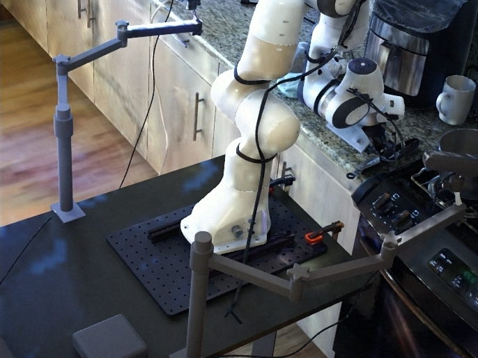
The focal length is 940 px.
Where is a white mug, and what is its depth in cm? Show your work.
Position in the image: (453, 104)
Opposite edges: (447, 123), (462, 76)
Span in the image = √((462 − 447)² + (123 − 76)²) = 49 px
Actual span ≈ 14.5 cm
Depth = focal length × actual span / span in the image = 940 × 14.5 / 49 = 278.2 cm
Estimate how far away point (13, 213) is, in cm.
354.2
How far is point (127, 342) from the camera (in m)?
1.97
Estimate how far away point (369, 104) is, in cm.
221.5
